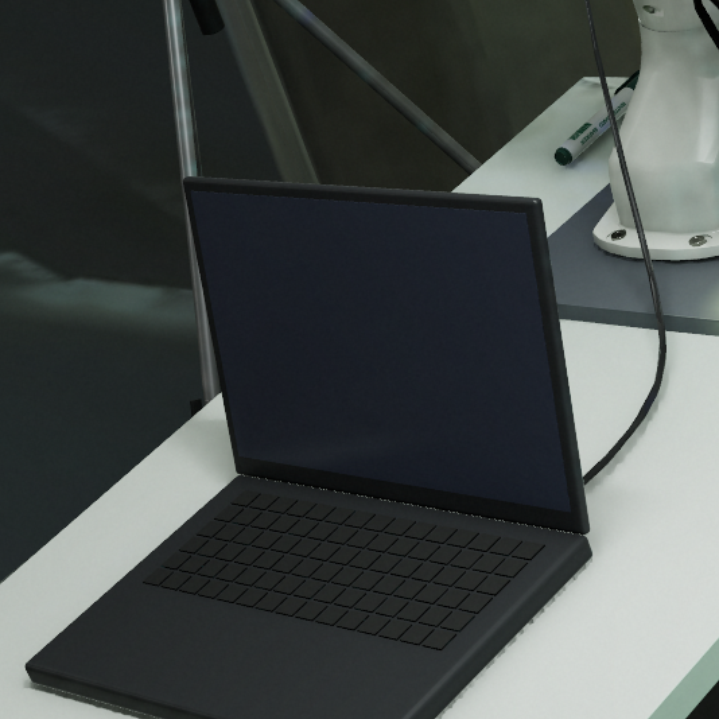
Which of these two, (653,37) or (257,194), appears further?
(653,37)

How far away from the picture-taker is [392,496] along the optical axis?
1.851 metres

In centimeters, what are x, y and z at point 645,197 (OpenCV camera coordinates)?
(21.6, -12.3, 203.5)

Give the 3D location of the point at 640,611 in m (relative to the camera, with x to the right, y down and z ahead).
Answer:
(0.174, 0.156, 1.674)

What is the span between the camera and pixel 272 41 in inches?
138.99

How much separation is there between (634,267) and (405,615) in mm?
432

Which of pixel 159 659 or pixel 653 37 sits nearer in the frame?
pixel 159 659

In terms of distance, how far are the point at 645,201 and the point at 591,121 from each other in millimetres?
270

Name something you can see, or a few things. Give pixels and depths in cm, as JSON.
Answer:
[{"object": "green marker", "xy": [591, 131], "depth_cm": 228.5}, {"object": "laptop", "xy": [334, 354], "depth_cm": 184.5}]

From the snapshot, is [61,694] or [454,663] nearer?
[454,663]

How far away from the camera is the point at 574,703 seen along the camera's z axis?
1616 millimetres

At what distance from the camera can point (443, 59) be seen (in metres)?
3.318

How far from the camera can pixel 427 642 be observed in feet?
5.538

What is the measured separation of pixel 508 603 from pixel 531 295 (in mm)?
195

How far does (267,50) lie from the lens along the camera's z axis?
3.544 metres

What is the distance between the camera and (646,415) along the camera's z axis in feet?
6.154

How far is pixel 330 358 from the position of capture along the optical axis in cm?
185.0

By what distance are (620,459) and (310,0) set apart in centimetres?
169.4
